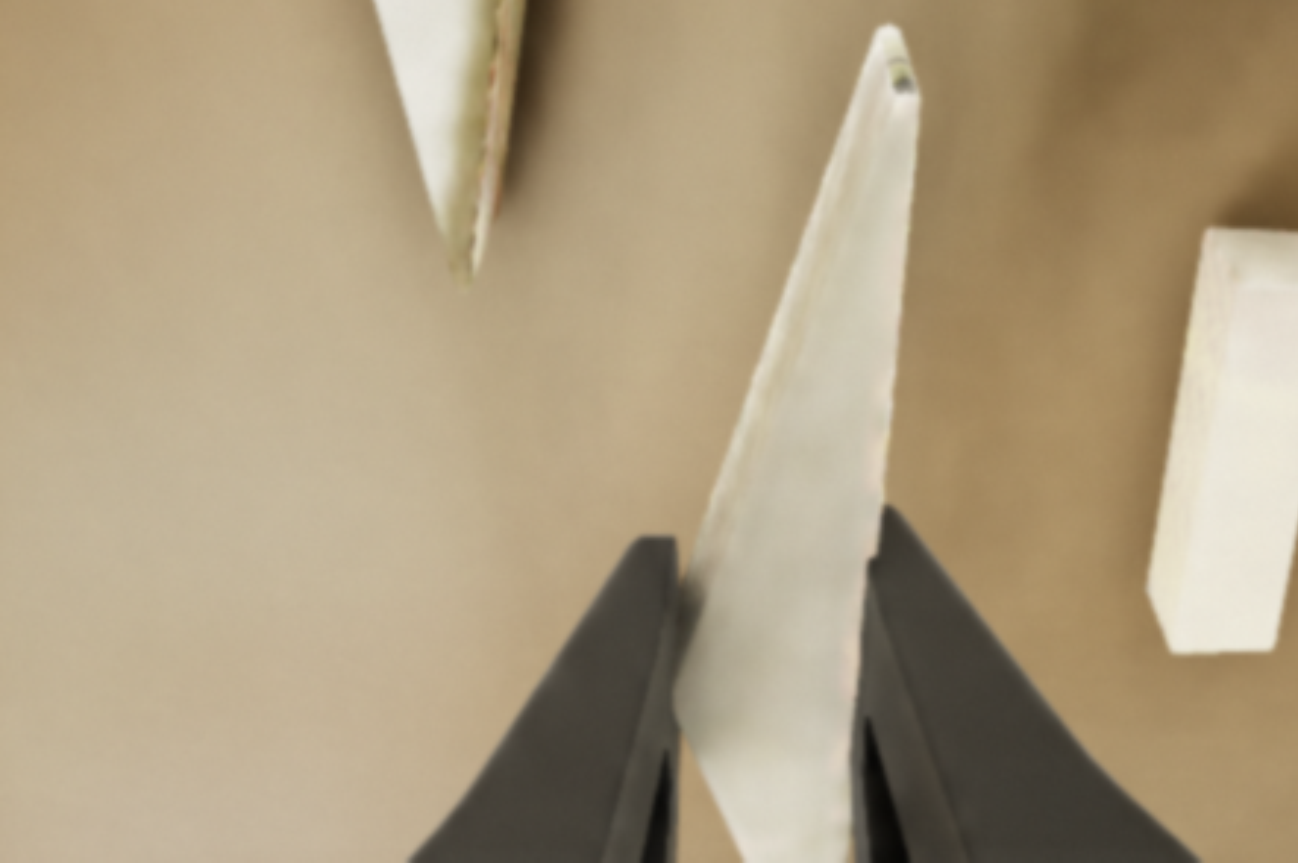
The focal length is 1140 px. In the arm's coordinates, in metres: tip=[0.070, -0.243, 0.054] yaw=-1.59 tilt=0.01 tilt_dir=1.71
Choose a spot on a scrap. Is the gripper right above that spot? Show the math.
Scrap: pixel (1211, 482)
Going straight down, the gripper lands at: (762, 366)
Offset right in the picture ≈ 0.041 m
Offset up in the picture ≈ -0.005 m
Picture right, in the arm's axes = (cos(yaw), sin(yaw)) = (cos(-1.59), sin(-1.59)) = (-0.019, -1.000)
Picture up, in the arm's axes = (-sin(yaw), cos(yaw)) = (1.000, -0.019)
Move = offset right × picture right + offset up × picture up = 0.041 × (-0.019, -1.000) + (-0.005) × (1.000, -0.019) = (-0.006, -0.041) m
Target = tip + move = (0.070, -0.243) + (-0.006, -0.041) = (0.064, -0.284) m
Length of the move = √((-0.006)² + (-0.041)²) = 0.041 m
Lined up (within 0.02 m)? 0.041 ≥ 0.02, so no
